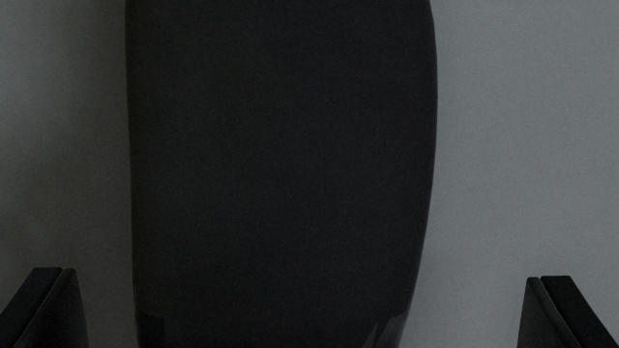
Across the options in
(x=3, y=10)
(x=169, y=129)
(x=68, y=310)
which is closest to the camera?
(x=169, y=129)

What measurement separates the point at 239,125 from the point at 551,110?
8.3 centimetres

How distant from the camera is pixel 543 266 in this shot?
150mm

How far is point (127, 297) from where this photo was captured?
0.153m

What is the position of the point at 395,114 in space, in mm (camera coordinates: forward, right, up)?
(79, 10, 7)

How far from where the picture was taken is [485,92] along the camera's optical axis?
0.440 feet

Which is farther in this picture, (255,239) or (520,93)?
(520,93)

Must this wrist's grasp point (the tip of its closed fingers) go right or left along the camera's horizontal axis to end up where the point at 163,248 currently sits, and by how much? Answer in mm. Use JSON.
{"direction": "left", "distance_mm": 17}

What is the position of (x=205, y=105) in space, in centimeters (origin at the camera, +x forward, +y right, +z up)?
(7.5, -1.2, 0.8)

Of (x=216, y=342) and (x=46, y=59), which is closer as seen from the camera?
(x=216, y=342)

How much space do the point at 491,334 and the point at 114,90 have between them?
0.103m

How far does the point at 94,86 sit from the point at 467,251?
0.291 feet

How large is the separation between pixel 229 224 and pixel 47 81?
7.2 centimetres

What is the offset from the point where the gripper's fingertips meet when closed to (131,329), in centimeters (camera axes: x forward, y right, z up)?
(4.0, -4.2, -1.5)

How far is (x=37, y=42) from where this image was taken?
0.130 m

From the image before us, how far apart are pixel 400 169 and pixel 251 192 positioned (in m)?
0.019

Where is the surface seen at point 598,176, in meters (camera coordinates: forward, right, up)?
(0.141, 0.062, -0.001)

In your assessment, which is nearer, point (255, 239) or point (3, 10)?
point (255, 239)

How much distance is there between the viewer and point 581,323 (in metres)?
0.093

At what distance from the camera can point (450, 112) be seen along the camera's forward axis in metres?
0.136

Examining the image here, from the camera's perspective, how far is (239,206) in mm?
80

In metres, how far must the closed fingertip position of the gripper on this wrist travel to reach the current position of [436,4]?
0.062

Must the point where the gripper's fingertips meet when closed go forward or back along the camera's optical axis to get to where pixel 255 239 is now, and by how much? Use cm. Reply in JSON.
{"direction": "back", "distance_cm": 3.4}

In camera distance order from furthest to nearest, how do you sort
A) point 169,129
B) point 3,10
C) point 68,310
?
point 3,10 > point 68,310 > point 169,129

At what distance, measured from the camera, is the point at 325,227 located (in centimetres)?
8.3

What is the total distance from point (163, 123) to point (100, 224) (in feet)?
0.255

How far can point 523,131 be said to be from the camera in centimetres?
13.7
